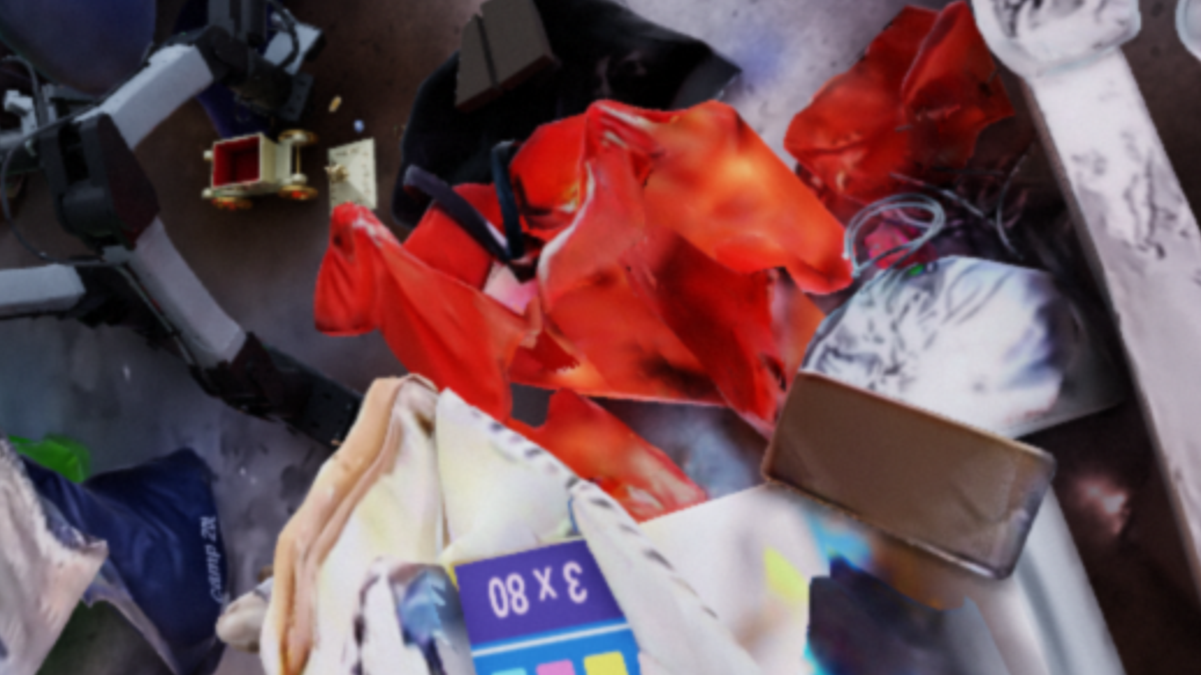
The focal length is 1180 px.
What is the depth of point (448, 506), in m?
0.806
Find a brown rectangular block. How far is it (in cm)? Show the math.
Position in the image: (849, 467)
Opposite edges: (779, 418), (1033, 520)
Size in the image = sqrt((1033 - 779)^2 + (520 - 418)^2) = 274 px
Physical size ≈ 16.3 cm
Distance from the camera = focal length * physical size / size in the image = 1180 * 16.3 / 274 = 70.2 cm
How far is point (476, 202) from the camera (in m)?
1.165
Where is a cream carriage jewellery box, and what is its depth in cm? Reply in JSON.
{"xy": [239, 170], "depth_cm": 165.7}
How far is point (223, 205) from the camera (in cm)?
169.2
